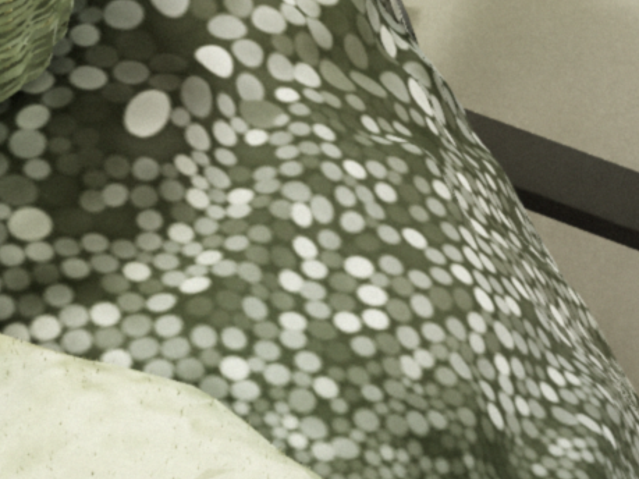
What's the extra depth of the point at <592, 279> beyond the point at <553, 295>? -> ~34.2 inches
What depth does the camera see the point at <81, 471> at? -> ~18.7 inches
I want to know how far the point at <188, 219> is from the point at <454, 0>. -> ~50.0 inches
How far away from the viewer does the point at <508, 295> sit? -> ~26.4 inches
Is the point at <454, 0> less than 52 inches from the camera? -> no
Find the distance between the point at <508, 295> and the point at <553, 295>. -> ~3.3 inches
